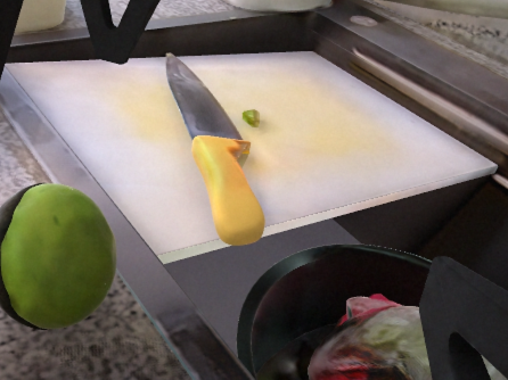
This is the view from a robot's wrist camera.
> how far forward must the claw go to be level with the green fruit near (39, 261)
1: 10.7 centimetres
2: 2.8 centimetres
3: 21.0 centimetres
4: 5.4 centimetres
1
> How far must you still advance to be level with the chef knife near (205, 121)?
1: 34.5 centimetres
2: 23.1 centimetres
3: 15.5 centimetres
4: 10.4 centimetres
1
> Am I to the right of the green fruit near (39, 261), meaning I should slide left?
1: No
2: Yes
2
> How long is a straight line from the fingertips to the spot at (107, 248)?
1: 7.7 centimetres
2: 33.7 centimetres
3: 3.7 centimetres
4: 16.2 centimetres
4
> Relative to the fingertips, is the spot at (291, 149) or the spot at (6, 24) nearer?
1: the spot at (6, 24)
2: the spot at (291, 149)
1
